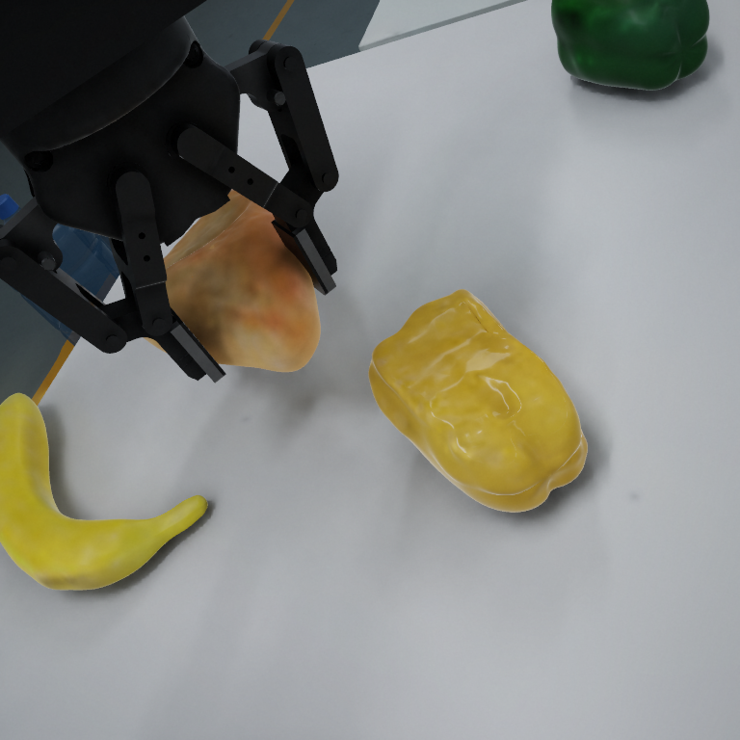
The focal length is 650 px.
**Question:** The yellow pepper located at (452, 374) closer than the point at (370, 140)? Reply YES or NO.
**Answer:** YES

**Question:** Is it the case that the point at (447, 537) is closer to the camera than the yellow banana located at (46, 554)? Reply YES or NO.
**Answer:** YES

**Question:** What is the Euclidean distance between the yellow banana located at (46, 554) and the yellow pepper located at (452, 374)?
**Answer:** 21.3 centimetres or so.

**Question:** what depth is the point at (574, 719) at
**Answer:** Around 21.2 centimetres.

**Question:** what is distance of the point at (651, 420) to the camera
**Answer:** Approximately 26.7 centimetres.

